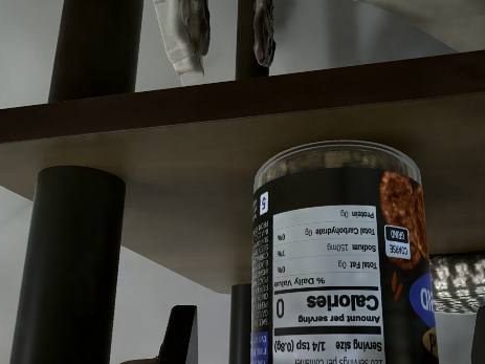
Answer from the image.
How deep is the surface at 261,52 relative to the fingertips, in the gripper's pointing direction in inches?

9.5

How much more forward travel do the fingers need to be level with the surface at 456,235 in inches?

2.9

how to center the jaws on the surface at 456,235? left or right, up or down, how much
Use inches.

right 2.9, then up 0.1

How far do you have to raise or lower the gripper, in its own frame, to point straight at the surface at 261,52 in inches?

up 3.6

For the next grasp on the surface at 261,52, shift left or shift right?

left

